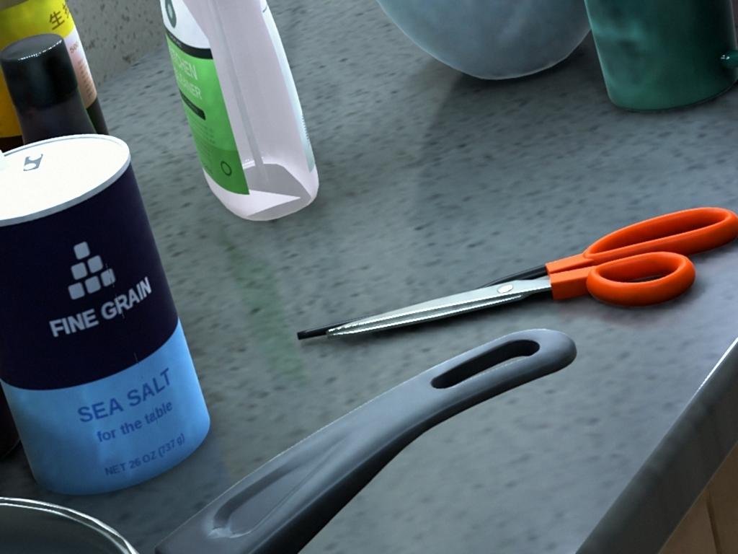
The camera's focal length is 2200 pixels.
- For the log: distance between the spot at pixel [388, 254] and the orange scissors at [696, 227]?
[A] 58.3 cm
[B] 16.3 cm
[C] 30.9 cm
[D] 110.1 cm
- B
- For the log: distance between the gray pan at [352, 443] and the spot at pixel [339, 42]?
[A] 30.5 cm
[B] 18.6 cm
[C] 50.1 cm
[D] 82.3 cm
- D
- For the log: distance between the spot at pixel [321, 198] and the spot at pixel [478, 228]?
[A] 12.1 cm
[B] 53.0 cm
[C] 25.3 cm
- A
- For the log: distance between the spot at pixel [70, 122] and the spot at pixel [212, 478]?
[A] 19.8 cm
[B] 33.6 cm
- A
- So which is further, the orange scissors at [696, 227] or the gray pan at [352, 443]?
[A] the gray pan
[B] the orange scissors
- B
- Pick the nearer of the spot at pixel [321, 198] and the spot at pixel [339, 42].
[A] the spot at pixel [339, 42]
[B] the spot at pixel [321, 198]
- B
